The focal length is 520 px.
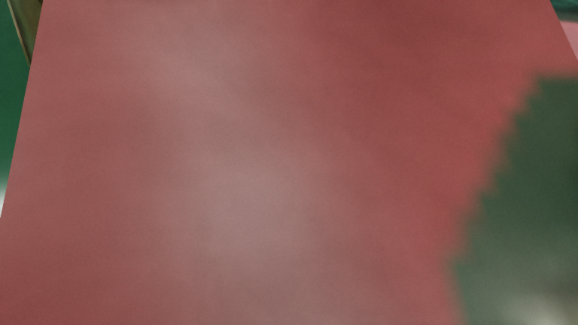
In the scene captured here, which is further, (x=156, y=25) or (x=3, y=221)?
(x=156, y=25)

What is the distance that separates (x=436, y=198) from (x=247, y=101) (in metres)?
0.04

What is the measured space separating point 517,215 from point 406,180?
0.84 inches

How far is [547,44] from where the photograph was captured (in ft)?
0.38

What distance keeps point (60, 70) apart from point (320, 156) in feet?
0.21

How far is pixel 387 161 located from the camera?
10.3 centimetres

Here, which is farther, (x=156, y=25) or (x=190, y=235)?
(x=156, y=25)

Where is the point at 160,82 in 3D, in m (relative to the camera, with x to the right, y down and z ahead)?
(-0.028, -0.018, 0.114)

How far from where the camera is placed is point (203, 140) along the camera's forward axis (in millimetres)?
107

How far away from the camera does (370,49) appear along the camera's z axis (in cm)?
11.6

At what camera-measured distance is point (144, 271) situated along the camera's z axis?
3.74 inches

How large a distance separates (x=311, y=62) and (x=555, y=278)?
64 mm

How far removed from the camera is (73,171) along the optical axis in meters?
0.10

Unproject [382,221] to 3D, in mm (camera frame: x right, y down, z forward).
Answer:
(18, 11, 97)

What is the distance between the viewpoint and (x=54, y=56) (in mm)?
121

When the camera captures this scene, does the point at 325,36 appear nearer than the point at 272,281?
No

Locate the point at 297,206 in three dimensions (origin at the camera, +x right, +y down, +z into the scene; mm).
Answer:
(2, 8, 99)

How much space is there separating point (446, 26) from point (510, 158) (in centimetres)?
3.6

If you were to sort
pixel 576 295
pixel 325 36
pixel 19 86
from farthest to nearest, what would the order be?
pixel 19 86
pixel 325 36
pixel 576 295

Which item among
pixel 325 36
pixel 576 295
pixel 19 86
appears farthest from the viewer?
pixel 19 86

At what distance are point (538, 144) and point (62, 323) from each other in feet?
0.32

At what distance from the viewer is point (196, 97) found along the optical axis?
0.367 ft

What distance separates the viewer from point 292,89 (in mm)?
111
